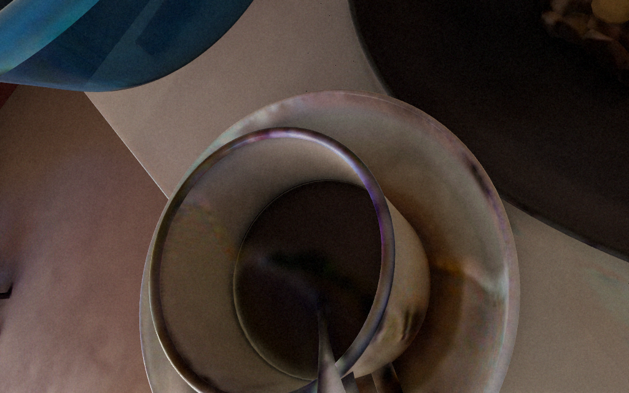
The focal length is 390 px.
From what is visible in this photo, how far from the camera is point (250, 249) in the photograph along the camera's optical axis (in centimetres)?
22.1

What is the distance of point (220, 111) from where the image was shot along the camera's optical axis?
33.7 cm

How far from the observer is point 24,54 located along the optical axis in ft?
0.431

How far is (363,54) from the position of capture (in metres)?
0.288

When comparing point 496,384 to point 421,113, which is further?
point 421,113

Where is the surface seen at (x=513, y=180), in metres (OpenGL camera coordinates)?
(0.113, 0.009, -0.223)

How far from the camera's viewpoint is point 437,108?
266 mm

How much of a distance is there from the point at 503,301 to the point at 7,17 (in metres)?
0.194

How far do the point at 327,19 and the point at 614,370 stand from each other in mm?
288

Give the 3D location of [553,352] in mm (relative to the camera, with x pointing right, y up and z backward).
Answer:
(114, -74, -188)

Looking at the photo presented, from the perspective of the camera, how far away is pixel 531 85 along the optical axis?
1.059 feet

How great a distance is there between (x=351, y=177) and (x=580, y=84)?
0.261 meters

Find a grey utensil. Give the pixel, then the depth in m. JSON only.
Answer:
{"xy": [325, 384], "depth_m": 0.119}

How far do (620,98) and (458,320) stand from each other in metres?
0.262

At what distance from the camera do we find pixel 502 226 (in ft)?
0.462

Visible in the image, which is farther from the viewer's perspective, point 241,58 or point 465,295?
point 241,58

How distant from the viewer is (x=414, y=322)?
0.183 metres

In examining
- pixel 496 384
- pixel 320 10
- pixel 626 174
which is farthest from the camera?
pixel 320 10
